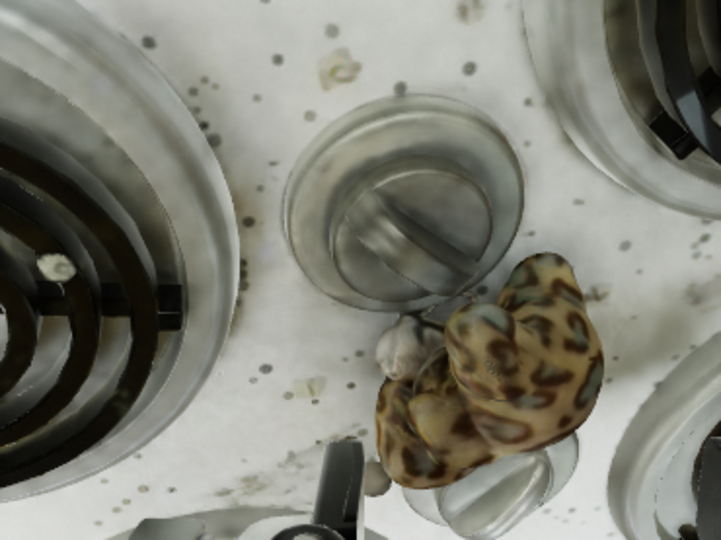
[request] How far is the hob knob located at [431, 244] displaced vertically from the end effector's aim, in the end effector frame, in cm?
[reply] 4.5 up
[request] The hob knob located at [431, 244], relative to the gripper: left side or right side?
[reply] left
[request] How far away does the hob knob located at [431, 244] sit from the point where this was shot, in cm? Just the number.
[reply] 16.6
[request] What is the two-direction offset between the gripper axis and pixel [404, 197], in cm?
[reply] 2.5 left, 5.4 up
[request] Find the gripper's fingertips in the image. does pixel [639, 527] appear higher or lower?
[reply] lower
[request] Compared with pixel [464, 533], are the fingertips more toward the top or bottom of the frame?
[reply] top
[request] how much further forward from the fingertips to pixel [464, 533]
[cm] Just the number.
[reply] 5.1
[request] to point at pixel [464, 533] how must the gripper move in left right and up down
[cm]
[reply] 0.7 left, 4.5 down
